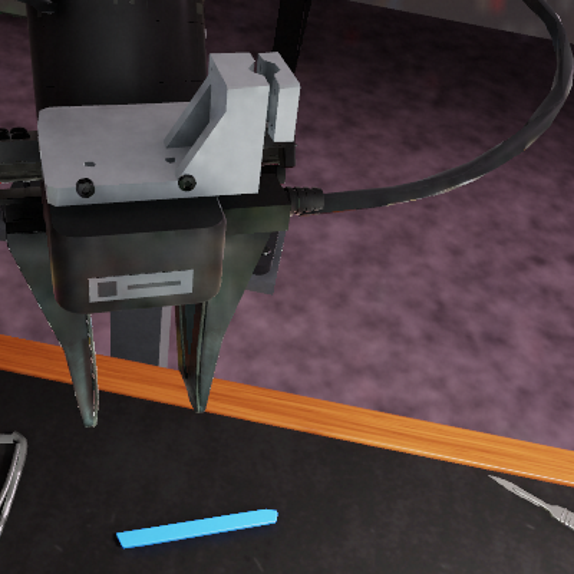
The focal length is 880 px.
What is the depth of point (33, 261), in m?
0.265
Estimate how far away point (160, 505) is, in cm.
51.6
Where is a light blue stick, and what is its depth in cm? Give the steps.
Position in the image: (129, 540)
Opposite edges: (119, 541), (276, 515)
Apparent size = sqrt((276 - 119)^2 + (541 - 515)^2) = 159 px
Real size: about 9.2 cm
Distance from the camera = focal length * real size / apparent size = 880 * 9.2 / 159 = 50.9 cm
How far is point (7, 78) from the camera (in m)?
2.097
